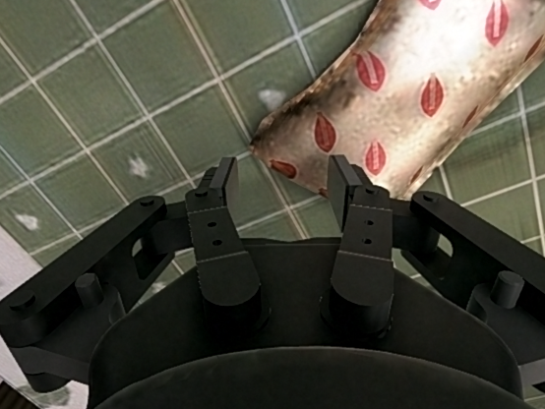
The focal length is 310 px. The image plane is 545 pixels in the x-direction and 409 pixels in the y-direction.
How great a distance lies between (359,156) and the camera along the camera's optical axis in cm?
17.5

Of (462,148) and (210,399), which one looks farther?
(462,148)

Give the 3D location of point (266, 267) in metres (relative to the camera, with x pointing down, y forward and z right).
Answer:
(0.016, 0.081, -0.002)

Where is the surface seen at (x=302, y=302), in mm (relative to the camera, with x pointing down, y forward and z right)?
(22, 71, 6)

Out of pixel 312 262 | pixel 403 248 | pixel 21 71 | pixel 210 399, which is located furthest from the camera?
pixel 21 71

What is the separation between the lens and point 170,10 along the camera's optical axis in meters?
0.163

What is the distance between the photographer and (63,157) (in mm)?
204

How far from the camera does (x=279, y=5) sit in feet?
0.530

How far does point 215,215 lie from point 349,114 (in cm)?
10.5

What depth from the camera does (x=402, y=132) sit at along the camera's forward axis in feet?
0.546

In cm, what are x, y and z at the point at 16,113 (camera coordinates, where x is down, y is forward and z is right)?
(-5.8, 19.0, -16.2)

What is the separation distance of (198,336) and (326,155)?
0.132 m

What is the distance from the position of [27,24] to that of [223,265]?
7.70 inches

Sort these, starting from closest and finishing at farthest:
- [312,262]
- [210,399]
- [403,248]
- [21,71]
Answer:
[210,399], [312,262], [403,248], [21,71]

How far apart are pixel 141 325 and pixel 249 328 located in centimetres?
2.3

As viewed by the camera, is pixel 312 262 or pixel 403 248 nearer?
pixel 312 262

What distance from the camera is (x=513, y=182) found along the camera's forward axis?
210 millimetres

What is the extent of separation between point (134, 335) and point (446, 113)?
16.9 cm

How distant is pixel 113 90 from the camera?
0.183m

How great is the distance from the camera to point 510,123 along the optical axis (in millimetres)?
191

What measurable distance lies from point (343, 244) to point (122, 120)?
17.1 centimetres

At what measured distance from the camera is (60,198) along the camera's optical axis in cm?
21.9
